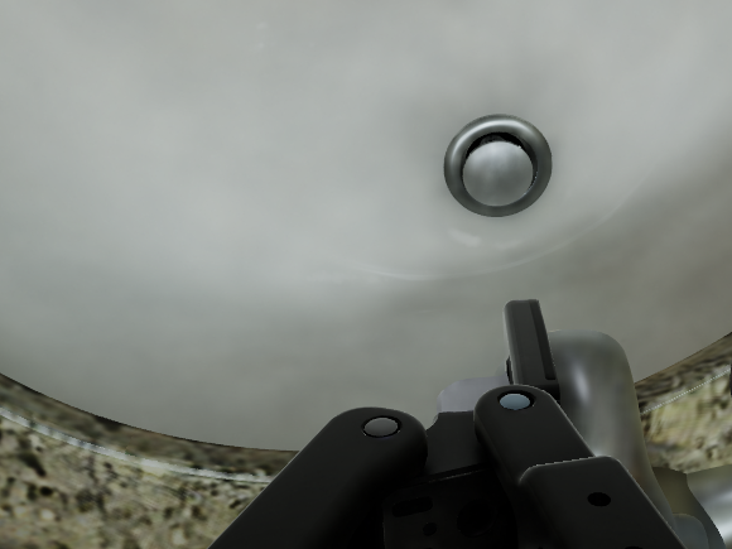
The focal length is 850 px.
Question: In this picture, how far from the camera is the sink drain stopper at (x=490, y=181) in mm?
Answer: 425mm

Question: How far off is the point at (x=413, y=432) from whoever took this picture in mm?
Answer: 112mm

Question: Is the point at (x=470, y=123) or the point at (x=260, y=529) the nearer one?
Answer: the point at (x=260, y=529)

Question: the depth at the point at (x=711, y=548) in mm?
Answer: 296mm

